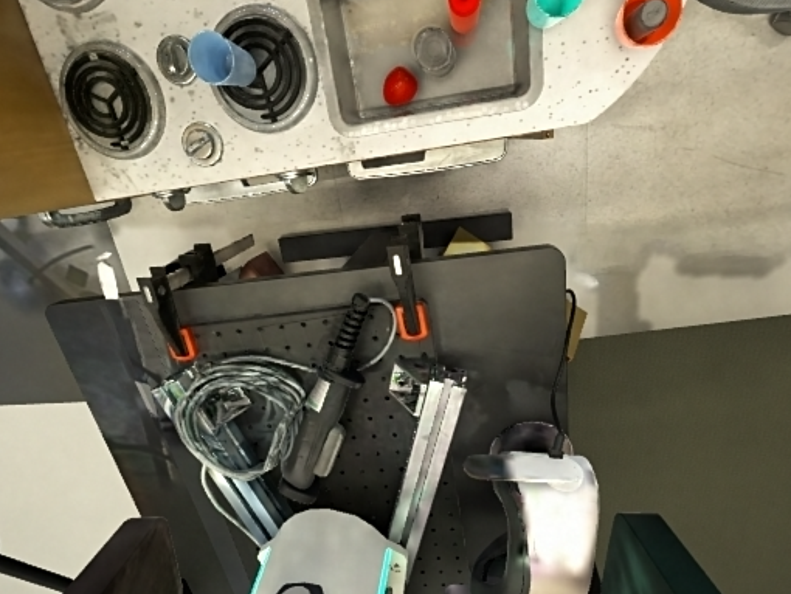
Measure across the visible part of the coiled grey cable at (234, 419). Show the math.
Actual size ~ 14.4 cm
Endpoints: (210, 468), (264, 359)
Apparent size = sqrt((264 - 210)**2 + (468 - 359)**2) = 122 px
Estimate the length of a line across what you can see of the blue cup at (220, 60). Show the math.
Actual size ~ 4.9 cm
Endpoints: (206, 83), (233, 43)
Apparent size = sqrt((233 - 206)**2 + (83 - 43)**2) = 48 px
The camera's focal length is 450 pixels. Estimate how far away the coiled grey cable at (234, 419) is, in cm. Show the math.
Depth = focal length * actual size / apparent size = 450 * 14.4 / 122 = 53.1 cm
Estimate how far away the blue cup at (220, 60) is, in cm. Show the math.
Depth = focal length * actual size / apparent size = 450 * 4.9 / 48 = 45.9 cm
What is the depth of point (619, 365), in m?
1.214
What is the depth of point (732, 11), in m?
0.559
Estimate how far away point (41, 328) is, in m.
1.385
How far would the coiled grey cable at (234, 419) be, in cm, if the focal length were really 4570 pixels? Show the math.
Depth = focal length * actual size / apparent size = 4570 * 14.4 / 122 = 539.4 cm
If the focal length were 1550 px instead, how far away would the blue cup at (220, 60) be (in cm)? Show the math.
Depth = focal length * actual size / apparent size = 1550 * 4.9 / 48 = 158.2 cm
